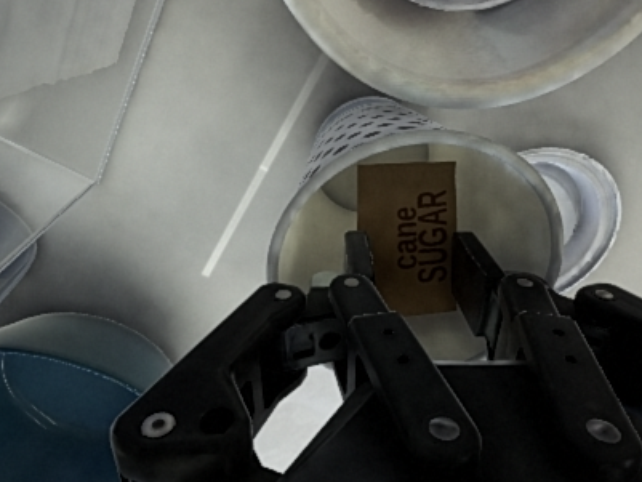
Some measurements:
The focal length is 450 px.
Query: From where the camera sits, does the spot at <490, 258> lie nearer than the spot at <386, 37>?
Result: Yes
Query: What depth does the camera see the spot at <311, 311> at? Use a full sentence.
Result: The spot at <311, 311> sits 11.9 cm from the camera.
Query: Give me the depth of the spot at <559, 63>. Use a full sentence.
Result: The distance between the lens and the spot at <559, 63> is 16.6 cm.
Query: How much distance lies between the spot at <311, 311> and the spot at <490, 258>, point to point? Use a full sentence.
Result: Going straight from the spot at <311, 311> to the spot at <490, 258> covers 6.1 cm.
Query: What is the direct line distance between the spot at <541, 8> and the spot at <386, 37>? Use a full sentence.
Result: The distance separating the spot at <541, 8> and the spot at <386, 37> is roughly 6.5 cm.
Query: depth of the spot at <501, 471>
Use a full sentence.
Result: Looking through the camera, the spot at <501, 471> is about 7.0 cm away.
